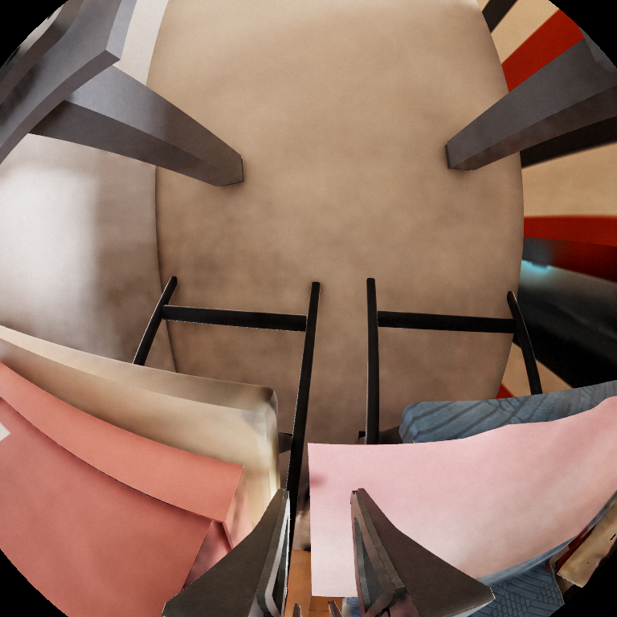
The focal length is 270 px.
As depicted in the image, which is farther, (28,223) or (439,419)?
(28,223)

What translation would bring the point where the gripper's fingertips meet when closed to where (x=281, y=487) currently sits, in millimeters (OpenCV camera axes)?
(-88, 459, 593)

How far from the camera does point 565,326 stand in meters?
0.31

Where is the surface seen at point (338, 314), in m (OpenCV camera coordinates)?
(0.060, 0.012, 0.538)

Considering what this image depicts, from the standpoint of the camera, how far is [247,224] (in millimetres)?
509

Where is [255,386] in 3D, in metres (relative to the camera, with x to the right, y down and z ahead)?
(-0.026, 0.038, 0.128)

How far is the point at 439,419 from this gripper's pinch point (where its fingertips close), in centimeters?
7.8

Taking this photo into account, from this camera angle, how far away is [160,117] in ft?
0.67

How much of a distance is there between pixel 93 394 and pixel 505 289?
0.68 m

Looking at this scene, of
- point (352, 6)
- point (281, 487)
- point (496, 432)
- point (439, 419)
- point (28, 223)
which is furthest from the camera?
point (281, 487)

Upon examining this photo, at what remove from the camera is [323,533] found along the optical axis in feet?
0.43

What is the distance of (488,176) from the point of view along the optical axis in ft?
1.41

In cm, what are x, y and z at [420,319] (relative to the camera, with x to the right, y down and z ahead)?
(20.5, 2.0, 46.4)

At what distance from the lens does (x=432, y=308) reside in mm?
515

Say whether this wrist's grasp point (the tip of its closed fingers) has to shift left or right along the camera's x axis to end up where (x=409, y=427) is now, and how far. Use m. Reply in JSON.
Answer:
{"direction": "right", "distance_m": 0.051}

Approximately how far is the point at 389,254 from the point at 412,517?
0.45 metres

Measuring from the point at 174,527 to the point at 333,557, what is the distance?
0.14 m

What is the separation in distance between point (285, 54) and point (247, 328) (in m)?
0.62

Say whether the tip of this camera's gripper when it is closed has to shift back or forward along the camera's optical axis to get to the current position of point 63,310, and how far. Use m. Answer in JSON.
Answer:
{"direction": "forward", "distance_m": 0.183}

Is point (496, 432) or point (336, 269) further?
point (336, 269)

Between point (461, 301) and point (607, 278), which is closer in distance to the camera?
point (607, 278)

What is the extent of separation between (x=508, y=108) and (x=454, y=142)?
18.4cm

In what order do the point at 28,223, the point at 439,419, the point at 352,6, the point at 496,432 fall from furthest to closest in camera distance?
the point at 352,6 > the point at 28,223 > the point at 439,419 > the point at 496,432

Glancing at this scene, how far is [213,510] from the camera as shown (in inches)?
3.46

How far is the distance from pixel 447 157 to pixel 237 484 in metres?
0.58

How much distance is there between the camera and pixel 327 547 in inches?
5.36

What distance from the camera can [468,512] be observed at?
0.12m
